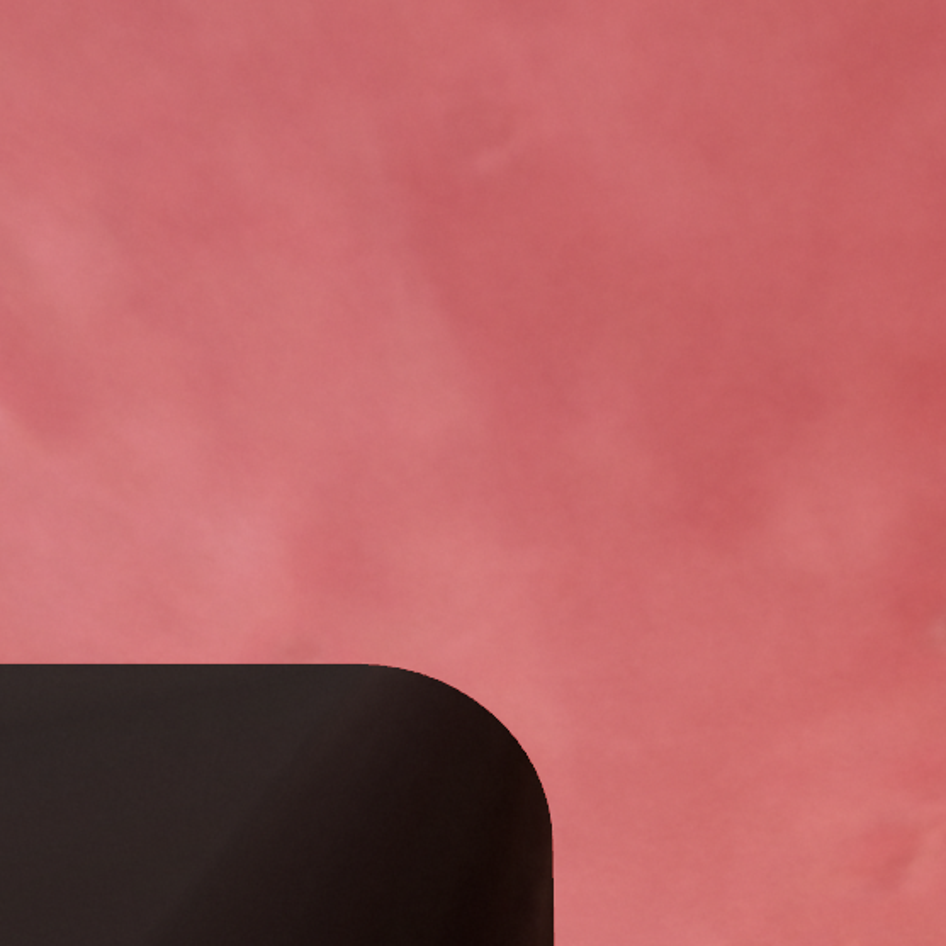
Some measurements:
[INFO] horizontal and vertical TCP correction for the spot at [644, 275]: 0 inches right / 2 inches up
